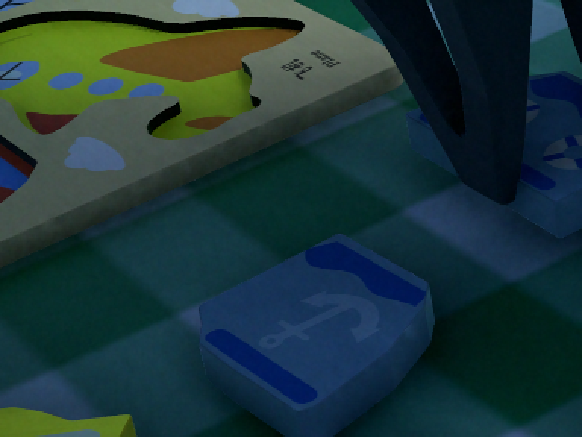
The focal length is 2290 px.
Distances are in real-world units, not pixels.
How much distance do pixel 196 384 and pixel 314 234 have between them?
52 millimetres

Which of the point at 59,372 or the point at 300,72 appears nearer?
the point at 59,372

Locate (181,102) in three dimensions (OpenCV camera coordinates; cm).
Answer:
(-2.4, -2.5, 49.9)

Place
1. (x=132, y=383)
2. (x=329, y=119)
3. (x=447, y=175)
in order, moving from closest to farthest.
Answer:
(x=132, y=383), (x=447, y=175), (x=329, y=119)

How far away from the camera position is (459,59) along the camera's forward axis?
39.9 cm

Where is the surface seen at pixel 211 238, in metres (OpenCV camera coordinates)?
(-0.016, 0.004, 0.451)

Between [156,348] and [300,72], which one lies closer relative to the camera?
[156,348]

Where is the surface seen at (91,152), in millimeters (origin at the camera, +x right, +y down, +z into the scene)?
(-42, -14, 479)

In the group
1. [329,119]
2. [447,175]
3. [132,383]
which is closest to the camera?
[132,383]

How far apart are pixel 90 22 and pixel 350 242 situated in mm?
143

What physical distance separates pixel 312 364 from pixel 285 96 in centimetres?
10.8

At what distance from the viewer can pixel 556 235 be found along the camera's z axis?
1.373 feet

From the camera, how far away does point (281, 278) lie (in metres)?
0.42

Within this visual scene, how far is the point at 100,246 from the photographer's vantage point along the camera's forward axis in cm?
45.6

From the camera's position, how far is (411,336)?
39.8 centimetres

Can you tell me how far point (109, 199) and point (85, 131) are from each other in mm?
30

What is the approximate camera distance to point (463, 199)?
1.466ft

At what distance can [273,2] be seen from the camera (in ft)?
1.74

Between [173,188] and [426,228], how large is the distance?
0.194 feet

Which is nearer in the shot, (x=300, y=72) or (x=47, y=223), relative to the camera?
(x=47, y=223)

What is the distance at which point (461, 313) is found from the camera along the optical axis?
413 millimetres

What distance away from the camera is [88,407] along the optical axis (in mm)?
407

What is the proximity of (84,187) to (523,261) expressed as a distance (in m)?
0.10
